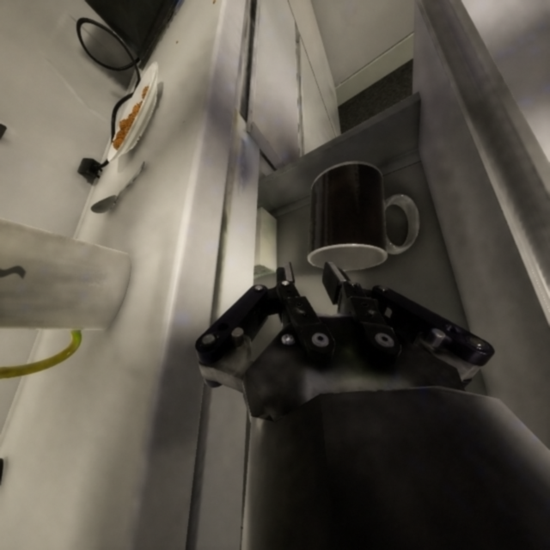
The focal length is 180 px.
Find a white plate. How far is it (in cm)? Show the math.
Location: (137, 129)
Endpoints: (115, 158), (157, 75)
Apparent size = sqrt((157 - 115)^2 + (158 - 75)^2) = 93 px
Actual size: about 14.5 cm
Distance from the camera = focal length * actual size / apparent size = 180 * 14.5 / 93 = 28.1 cm
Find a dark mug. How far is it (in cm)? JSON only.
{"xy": [359, 218], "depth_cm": 18.0}
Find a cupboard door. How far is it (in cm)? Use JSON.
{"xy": [303, 12], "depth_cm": 65.9}
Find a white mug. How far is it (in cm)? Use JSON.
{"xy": [65, 290], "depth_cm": 13.9}
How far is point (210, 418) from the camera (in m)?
0.155
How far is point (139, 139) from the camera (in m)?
0.317
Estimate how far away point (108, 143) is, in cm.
58.7
